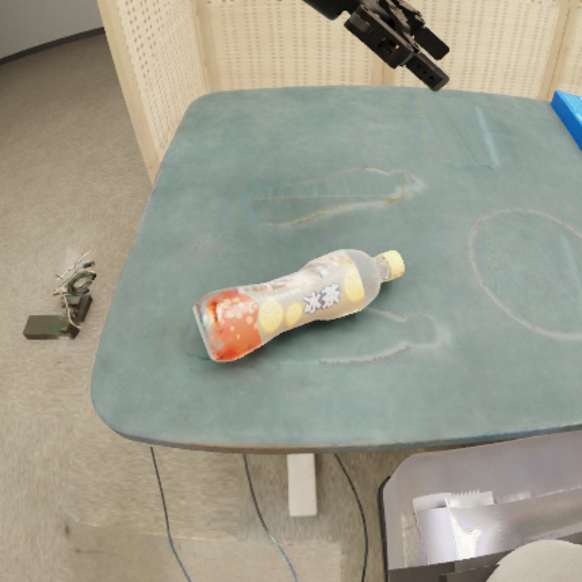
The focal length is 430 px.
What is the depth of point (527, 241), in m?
0.499
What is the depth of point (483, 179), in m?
0.577
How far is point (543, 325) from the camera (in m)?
0.423
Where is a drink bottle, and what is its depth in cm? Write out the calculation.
Position in the image: (344, 288)
Endpoints: (200, 333), (388, 270)
Size in pixels = √((388 − 200)² + (333 − 270)²) = 198 px
Physical size ≈ 19.8 cm
Depth = focal length × physical size ÷ size in pixels = 430 × 19.8 ÷ 198 = 43.0 cm
